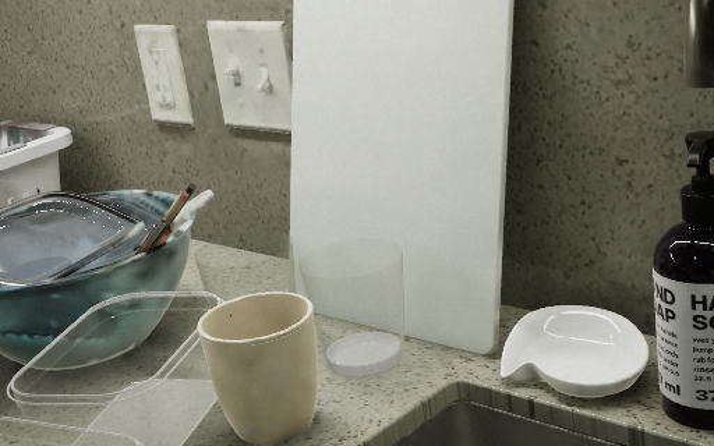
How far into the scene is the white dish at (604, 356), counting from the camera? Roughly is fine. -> 95 centimetres.
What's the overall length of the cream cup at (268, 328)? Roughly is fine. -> 12 centimetres.
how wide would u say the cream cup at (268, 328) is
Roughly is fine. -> 8 centimetres.
